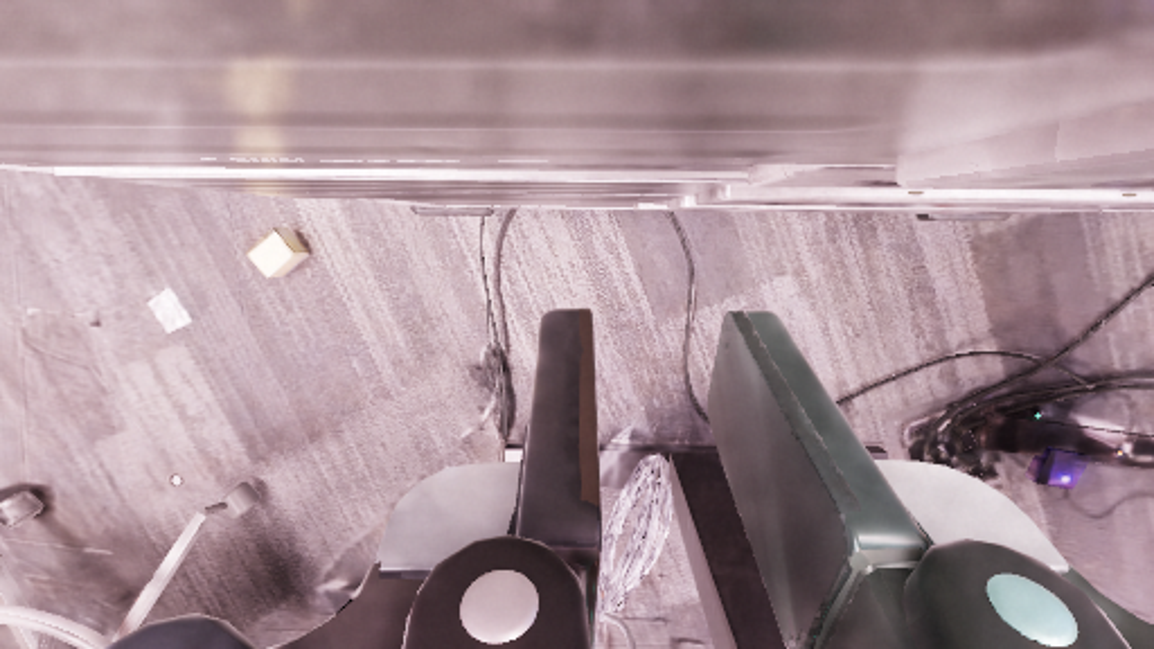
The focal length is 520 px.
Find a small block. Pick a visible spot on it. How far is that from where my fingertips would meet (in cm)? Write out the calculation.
Where the fingertips would meet: at (654, 360), depth ≈ 7.8 cm
Small block: at (280, 244), depth ≈ 79.9 cm
Forward = object depth − fingertip depth = 79.9 − 7.8 = 72.1 cm
Right of the fingertips ≈ -46.7 cm
Down from the fingertips ≈ -12.8 cm
Total distance = √(forward² + right² + down²) = √(72.1² + (-46.7)² + (-12.8)²) = 86.9 cm
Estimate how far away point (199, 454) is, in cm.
91.5
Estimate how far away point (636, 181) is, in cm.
16.8
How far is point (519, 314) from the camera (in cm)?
85.4
